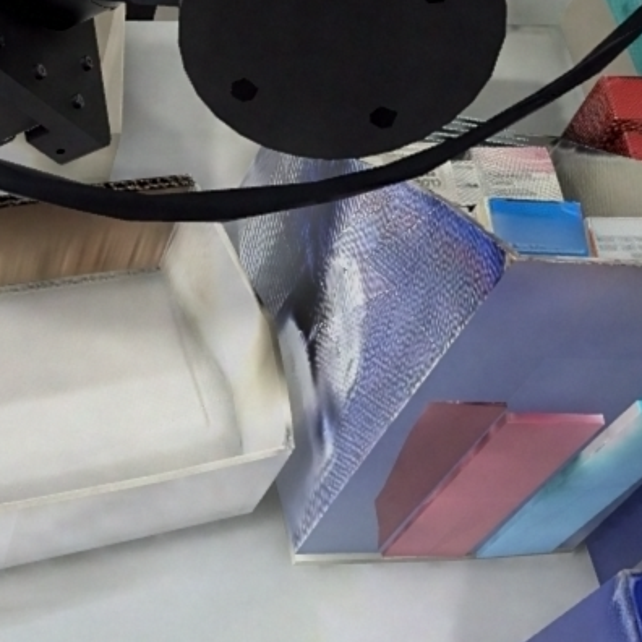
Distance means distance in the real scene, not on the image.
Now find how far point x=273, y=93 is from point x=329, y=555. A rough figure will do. 29 cm
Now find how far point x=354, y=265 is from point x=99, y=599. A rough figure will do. 15 cm
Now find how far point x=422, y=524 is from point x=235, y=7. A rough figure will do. 28 cm
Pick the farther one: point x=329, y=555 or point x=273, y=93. point x=329, y=555
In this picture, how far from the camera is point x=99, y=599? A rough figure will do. 49 cm
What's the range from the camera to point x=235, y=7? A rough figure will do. 24 cm
